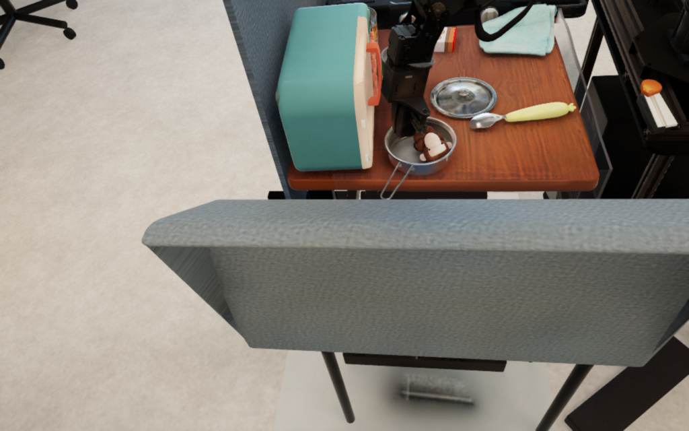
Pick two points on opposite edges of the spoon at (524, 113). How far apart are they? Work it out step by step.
Physical size ≈ 15.2 cm
Edges: (469, 122), (575, 106)
Apparent size = √((575 - 469)² + (122 - 106)²) = 107 px
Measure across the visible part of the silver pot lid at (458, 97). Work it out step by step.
Physical size ≈ 10.0 cm
Edges: (430, 97), (497, 97)
Apparent size = 497 - 430 = 67 px
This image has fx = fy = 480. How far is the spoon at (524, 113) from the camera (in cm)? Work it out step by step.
Depth = focal length · physical size / apparent size = 480 · 15.2 / 107 = 68.2 cm
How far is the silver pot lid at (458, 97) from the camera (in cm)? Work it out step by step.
Depth = focal length · physical size / apparent size = 480 · 10.0 / 67 = 71.6 cm
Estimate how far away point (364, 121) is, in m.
0.576
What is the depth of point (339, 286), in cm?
61.4
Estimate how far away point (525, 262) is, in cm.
53.3
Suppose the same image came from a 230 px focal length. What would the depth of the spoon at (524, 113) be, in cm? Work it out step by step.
Depth = focal length · physical size / apparent size = 230 · 15.2 / 107 = 32.7 cm
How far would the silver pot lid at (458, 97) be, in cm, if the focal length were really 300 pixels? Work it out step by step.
Depth = focal length · physical size / apparent size = 300 · 10.0 / 67 = 44.8 cm
